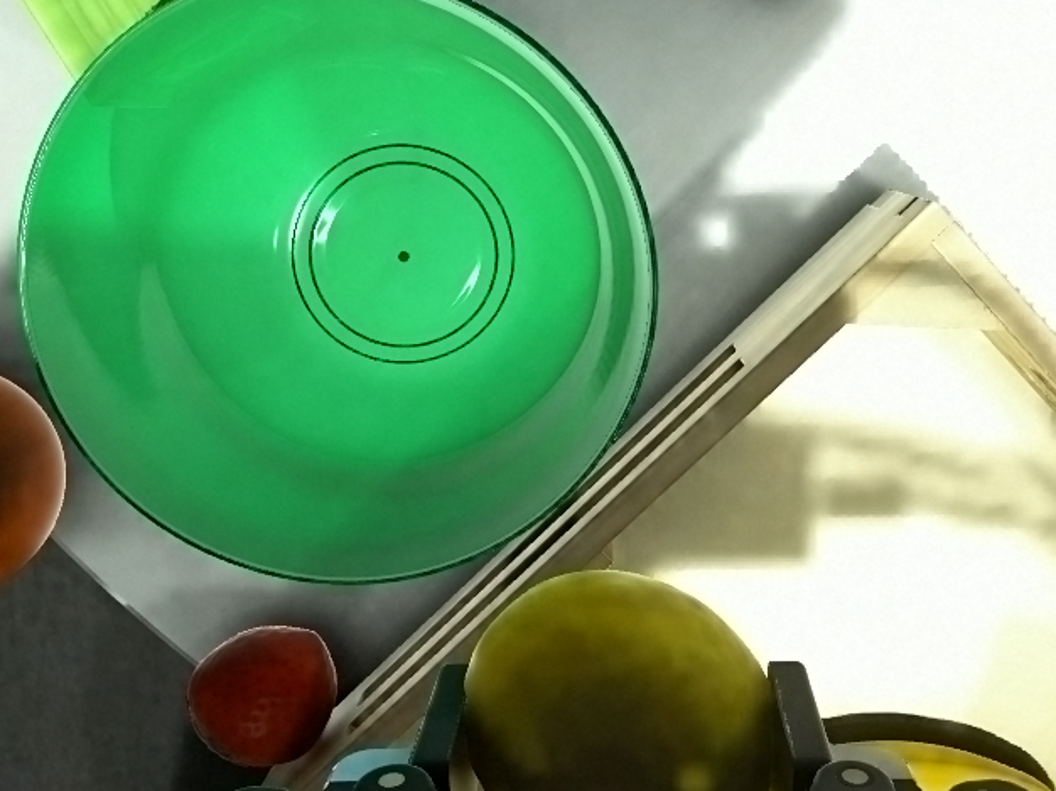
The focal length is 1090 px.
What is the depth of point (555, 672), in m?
0.179
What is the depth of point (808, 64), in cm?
32.8
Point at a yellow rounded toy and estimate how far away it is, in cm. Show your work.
Position in the image: (628, 785)
Edges: (465, 728), (772, 728)
Size in the image = 772 − 465 = 307 px
True size ≈ 5.3 cm
Distance from the camera = focal length × true size ÷ size in the image = 1090 × 5.3 ÷ 307 = 18.8 cm
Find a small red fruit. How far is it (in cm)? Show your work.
Position in the image: (296, 688)
Edges: (242, 632), (285, 762)
Size in the image = √((285 − 242)² + (762 − 632)²) = 137 px
True size ≈ 4.4 cm
Distance from the camera = focal length × true size ÷ size in the image = 1090 × 4.4 ÷ 137 = 35.0 cm
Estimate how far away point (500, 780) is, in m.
0.183
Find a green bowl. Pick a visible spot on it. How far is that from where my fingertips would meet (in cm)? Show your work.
Where the fingertips would meet: pixel (622, 695), depth ≈ 21.4 cm
Green bowl: pixel (427, 245), depth ≈ 33.8 cm
Forward = object depth − fingertip depth = 33.8 − 21.4 = 12.4 cm
Right of the fingertips ≈ -6.1 cm
Down from the fingertips ≈ -10.9 cm
Distance = √(forward² + right² + down²) = √(12.4² + (-6.1)² + (-10.9)²) = 17.6 cm
